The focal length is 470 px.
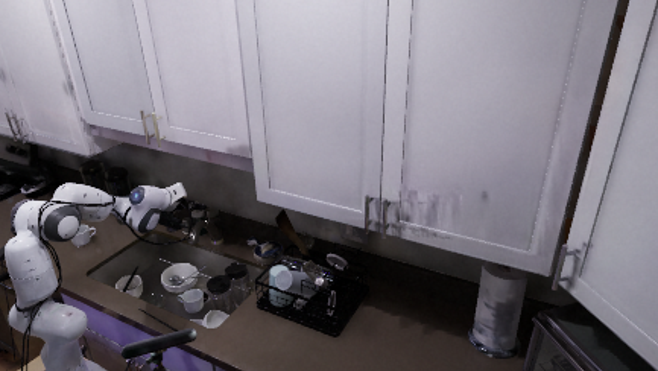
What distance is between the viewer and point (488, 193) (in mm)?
1192

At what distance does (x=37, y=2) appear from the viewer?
1.69m

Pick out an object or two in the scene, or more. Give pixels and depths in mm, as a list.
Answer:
- clear container (227, 306): 1882 mm
- paper towel roll (505, 289): 1426 mm
- white cabinet door (114, 43): 1608 mm

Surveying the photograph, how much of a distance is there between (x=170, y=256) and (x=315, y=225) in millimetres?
827

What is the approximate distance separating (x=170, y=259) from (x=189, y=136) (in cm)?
93.2

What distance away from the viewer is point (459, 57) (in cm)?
108.4

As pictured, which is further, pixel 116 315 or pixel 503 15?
pixel 116 315

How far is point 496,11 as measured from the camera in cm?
100.9

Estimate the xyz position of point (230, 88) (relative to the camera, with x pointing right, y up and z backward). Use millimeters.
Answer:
(-308, 300, -1443)

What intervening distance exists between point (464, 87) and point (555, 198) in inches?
13.33

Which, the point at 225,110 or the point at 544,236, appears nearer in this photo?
the point at 544,236

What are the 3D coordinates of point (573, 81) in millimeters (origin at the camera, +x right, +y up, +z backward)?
(513, 219, -990)

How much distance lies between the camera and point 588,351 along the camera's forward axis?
1199mm

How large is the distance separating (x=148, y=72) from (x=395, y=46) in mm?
900

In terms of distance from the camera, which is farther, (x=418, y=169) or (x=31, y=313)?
(x=31, y=313)

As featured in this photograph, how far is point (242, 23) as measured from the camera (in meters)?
1.32

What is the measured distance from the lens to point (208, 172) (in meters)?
2.13

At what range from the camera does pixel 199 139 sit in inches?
63.02
